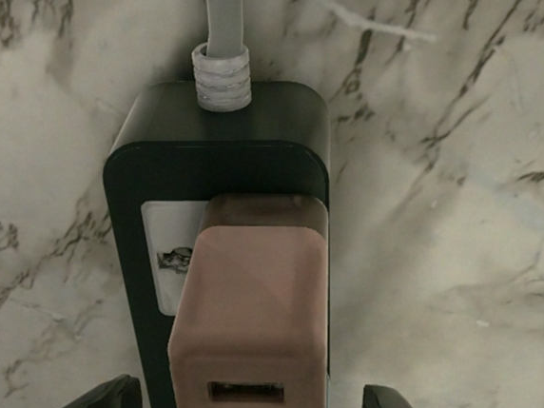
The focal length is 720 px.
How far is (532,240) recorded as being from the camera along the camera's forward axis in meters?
0.196

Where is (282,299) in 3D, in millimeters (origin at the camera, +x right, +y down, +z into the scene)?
(2, 16, 124)

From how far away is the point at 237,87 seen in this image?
160mm

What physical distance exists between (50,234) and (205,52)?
0.252 ft

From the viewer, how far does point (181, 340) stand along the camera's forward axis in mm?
119

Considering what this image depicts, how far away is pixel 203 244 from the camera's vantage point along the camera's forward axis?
0.457ft

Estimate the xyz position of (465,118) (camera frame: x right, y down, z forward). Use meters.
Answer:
(0.048, -0.021, 0.177)

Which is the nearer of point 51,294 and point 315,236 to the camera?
point 315,236

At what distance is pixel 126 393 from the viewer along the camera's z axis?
0.457 ft

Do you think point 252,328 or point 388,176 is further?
point 388,176

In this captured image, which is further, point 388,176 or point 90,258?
point 90,258

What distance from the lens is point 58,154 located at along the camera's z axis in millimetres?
191

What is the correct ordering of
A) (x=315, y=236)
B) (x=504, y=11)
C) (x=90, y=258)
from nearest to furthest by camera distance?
(x=315, y=236), (x=504, y=11), (x=90, y=258)

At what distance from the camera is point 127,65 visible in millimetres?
175

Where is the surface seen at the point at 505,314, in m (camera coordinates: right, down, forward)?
(0.070, 0.033, 0.212)

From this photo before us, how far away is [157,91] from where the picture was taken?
172mm

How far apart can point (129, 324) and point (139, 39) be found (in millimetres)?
93

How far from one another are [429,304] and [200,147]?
96 millimetres

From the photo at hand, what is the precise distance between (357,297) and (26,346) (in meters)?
0.106

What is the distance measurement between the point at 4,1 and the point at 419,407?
17.3 cm

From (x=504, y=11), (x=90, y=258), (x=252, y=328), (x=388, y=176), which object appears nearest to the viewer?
(x=252, y=328)

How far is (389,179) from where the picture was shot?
18.8 cm

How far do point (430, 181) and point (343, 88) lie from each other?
0.115 feet
